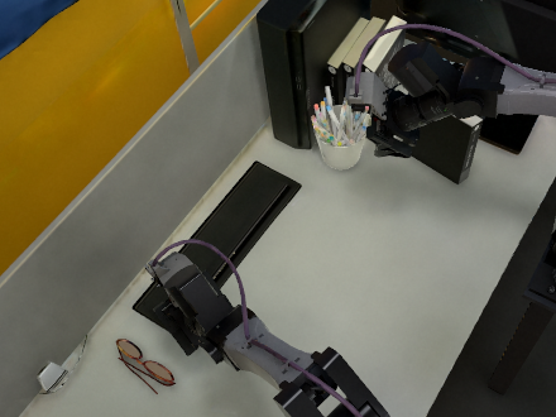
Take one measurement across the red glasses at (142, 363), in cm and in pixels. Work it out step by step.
True span ≈ 12.7 cm
Opposite edges: (117, 340), (167, 386)
Span in the image = sqrt((167 - 117)^2 + (386 - 340)^2) = 68 px
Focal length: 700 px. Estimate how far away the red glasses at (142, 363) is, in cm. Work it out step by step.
Depth = focal length * true span / span in the image = 700 * 12.7 / 68 = 130.7 cm
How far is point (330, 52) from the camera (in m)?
1.362
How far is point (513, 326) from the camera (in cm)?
207.7
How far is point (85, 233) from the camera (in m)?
1.113
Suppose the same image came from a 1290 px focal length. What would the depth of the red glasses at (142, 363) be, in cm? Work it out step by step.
Depth = focal length * true span / span in the image = 1290 * 12.7 / 68 = 240.9 cm
